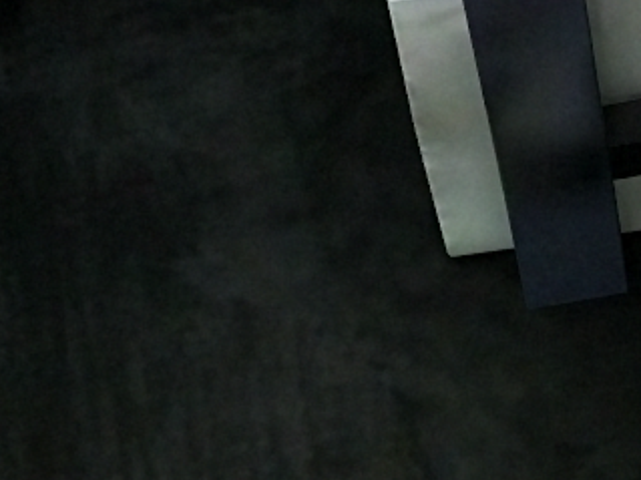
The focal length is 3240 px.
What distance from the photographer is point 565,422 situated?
2293 mm

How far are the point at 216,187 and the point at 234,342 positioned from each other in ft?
0.445

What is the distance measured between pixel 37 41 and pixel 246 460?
41.8 centimetres

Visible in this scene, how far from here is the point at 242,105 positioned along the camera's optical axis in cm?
247.3

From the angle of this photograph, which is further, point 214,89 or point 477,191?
point 214,89

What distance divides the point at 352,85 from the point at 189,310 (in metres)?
0.223

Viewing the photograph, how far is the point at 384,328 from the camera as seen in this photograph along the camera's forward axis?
92.67 inches

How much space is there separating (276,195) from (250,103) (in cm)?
8.7

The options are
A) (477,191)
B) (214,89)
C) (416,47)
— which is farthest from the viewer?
(214,89)

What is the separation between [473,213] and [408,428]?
161mm

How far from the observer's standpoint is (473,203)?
2.311 m

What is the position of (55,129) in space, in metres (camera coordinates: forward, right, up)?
(2.488, -0.204, 0.085)

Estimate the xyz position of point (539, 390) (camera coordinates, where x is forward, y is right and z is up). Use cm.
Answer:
(230.9, 15.6, -10.7)

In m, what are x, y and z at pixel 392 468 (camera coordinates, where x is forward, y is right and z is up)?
(2.295, 0.051, -0.162)

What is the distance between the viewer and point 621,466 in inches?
89.30

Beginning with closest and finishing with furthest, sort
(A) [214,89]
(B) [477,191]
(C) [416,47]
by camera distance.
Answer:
(C) [416,47]
(B) [477,191]
(A) [214,89]

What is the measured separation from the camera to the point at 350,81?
8.099 ft

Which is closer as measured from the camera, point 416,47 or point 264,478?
point 416,47

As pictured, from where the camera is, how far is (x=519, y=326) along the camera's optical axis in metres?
2.338

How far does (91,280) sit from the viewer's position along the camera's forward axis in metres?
2.413

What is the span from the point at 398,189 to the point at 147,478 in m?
0.292

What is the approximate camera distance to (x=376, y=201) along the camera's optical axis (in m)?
2.410
